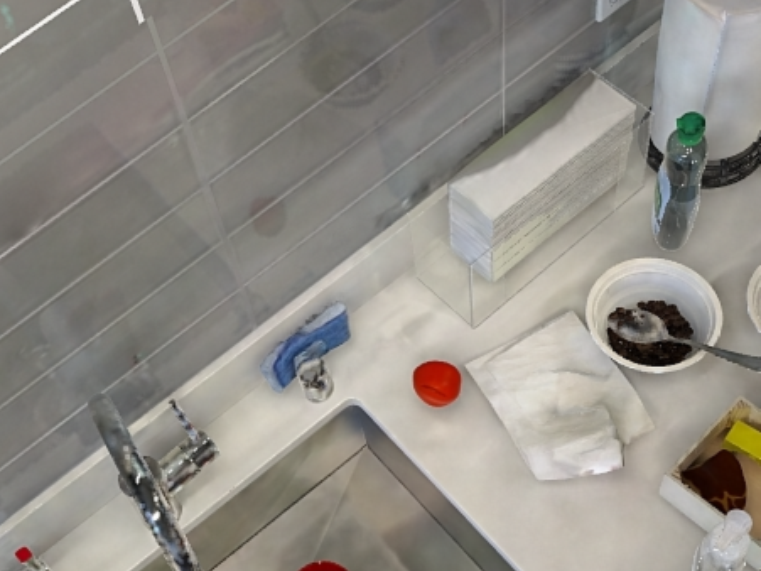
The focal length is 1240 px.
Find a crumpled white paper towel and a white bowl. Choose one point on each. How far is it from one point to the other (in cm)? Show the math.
Crumpled white paper towel: pixel (581, 413), depth: about 148.2 cm
White bowl: pixel (615, 294), depth: about 154.5 cm
Gap in the image plane: about 15.3 cm
Depth gap = 154.5 - 148.2 = 6.3 cm
Straight-line distance = sqrt(gap in the image plane^2 + depth gap^2) = sqrt(15.3^2 + 6.3^2) = 16.5 cm
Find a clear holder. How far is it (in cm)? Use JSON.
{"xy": [432, 228], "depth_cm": 157.5}
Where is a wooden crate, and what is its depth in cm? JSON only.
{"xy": [694, 456], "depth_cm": 142.9}
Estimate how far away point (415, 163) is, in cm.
149.6
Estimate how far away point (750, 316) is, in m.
1.463
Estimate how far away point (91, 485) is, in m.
1.503
